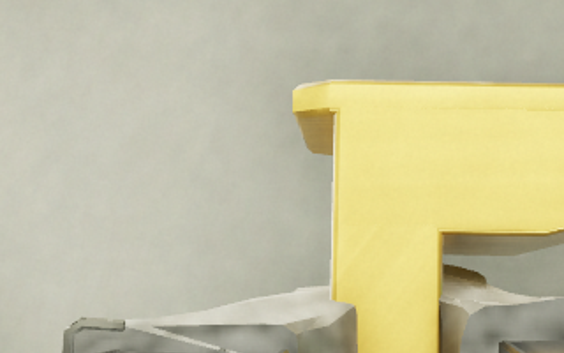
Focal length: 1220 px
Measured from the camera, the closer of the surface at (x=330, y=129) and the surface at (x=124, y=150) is the surface at (x=330, y=129).
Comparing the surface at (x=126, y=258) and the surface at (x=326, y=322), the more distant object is the surface at (x=126, y=258).
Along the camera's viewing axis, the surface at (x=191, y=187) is 14.3 centimetres out.
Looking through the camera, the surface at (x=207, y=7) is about 15.0 centimetres away.
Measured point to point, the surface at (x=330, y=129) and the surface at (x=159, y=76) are 7.8 centimetres apart.
